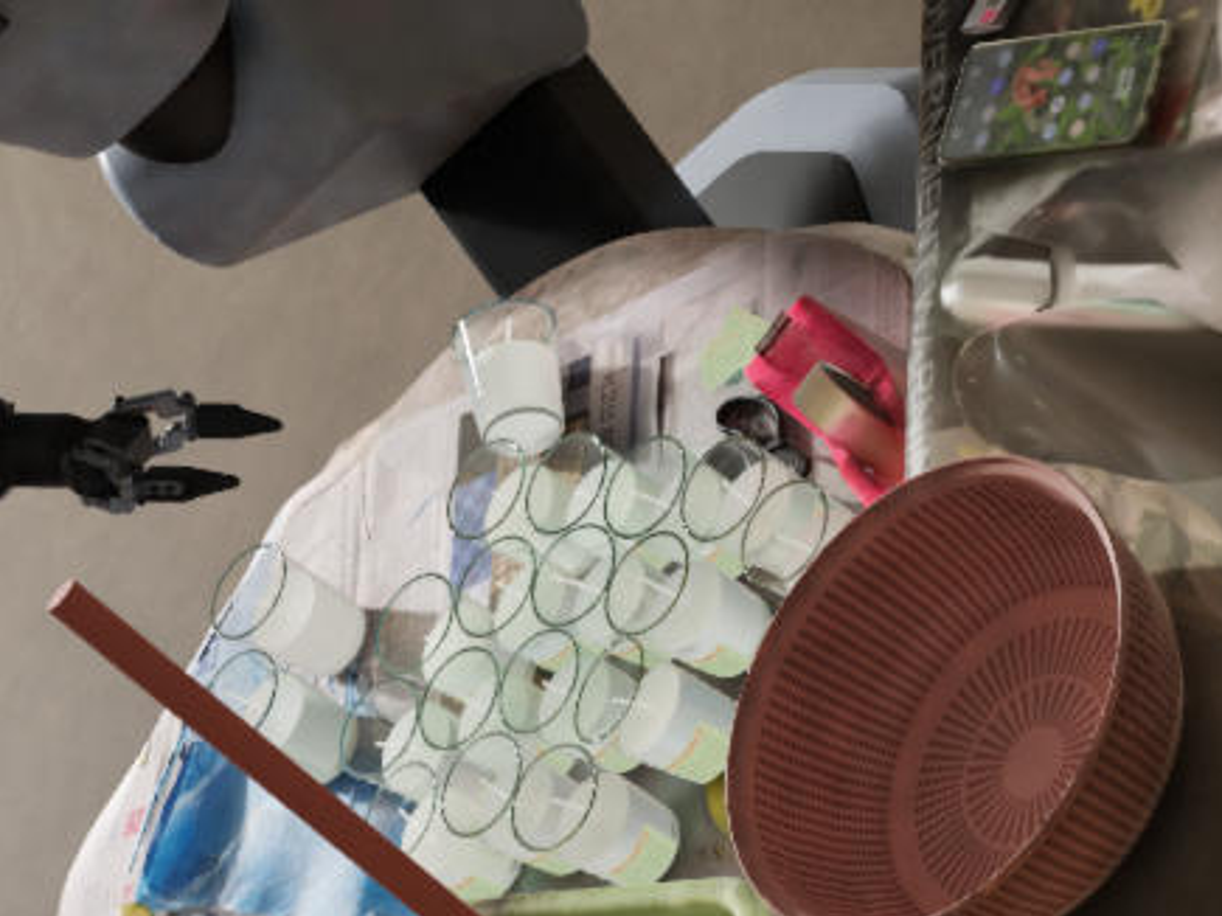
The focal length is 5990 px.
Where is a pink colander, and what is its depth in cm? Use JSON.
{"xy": [962, 715], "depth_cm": 319.8}
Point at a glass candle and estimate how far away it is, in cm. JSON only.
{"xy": [273, 594], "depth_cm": 394.4}
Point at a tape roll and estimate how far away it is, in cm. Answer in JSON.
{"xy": [852, 408], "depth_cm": 349.0}
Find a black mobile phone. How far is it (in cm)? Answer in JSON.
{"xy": [1111, 80], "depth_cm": 331.7}
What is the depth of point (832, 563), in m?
3.192
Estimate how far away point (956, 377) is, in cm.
331.4
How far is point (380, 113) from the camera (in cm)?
406.1
